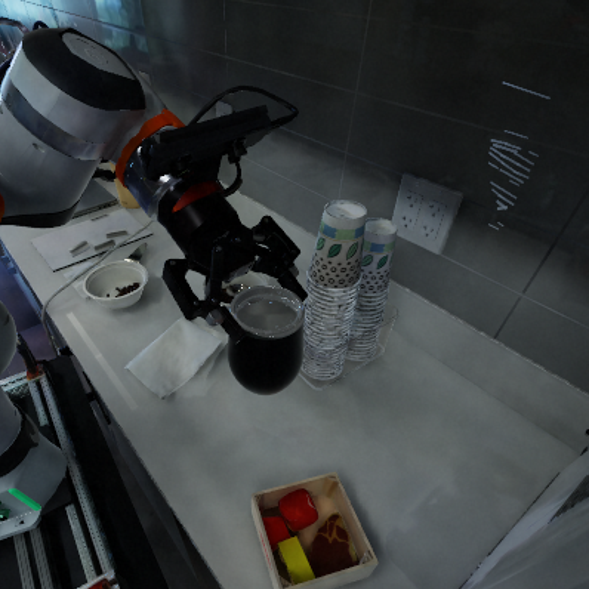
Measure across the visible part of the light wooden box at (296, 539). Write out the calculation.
Physical span ≈ 13.9 cm
Edges: (262, 550), (359, 521)
Apparent span = √((359 - 262)² + (550 - 521)²) = 101 px
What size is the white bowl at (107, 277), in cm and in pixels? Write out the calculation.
Physical span ≈ 14.5 cm
Edges: (81, 284), (144, 284)
Apparent span = 144 - 81 = 63 px
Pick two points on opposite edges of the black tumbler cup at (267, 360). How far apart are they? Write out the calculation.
Physical span ≈ 8.4 cm
Edges: (229, 367), (303, 354)
Apparent span = √((303 - 229)² + (367 - 354)²) = 75 px
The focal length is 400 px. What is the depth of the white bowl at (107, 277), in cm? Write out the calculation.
Distance from the camera = focal length · physical span / apparent span = 400 · 14.5 / 63 = 92.1 cm
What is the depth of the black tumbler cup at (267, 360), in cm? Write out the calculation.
Distance from the camera = focal length · physical span / apparent span = 400 · 8.4 / 75 = 44.8 cm
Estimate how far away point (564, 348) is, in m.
0.62
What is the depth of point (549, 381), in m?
0.66
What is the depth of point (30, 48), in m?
0.32
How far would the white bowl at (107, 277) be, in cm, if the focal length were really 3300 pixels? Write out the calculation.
Distance from the camera = focal length · physical span / apparent span = 3300 · 14.5 / 63 = 759.5 cm
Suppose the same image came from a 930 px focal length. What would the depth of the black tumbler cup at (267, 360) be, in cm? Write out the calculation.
Distance from the camera = focal length · physical span / apparent span = 930 · 8.4 / 75 = 104.2 cm
